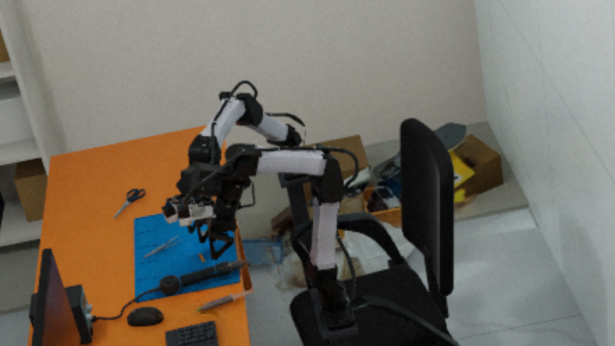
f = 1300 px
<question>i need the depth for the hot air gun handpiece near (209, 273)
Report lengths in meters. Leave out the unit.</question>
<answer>3.63</answer>
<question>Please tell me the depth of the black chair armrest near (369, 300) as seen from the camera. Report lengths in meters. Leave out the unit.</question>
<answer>3.59</answer>
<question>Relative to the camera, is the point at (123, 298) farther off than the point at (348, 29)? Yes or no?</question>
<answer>No</answer>
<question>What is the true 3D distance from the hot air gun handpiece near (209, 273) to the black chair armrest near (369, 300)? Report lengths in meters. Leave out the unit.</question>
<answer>0.45</answer>
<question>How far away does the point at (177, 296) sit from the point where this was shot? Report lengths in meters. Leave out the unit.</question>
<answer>3.62</answer>
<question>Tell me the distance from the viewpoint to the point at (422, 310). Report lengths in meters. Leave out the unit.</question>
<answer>3.86</answer>
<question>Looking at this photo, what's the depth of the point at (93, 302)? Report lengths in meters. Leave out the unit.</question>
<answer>3.66</answer>
